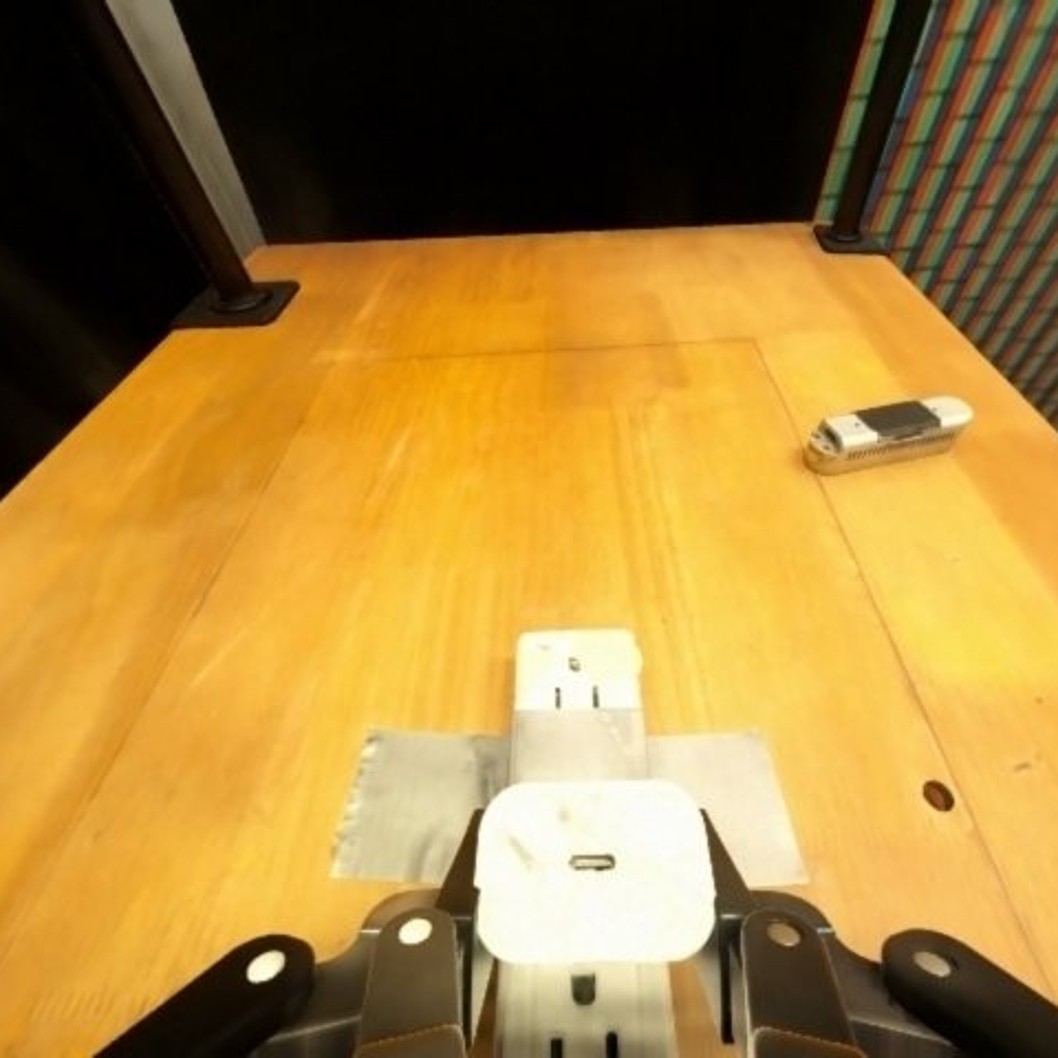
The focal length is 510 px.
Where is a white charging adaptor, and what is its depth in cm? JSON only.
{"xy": [560, 902], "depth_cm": 8.8}
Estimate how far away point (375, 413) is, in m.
0.329
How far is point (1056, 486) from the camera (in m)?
0.262
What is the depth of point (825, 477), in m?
0.273
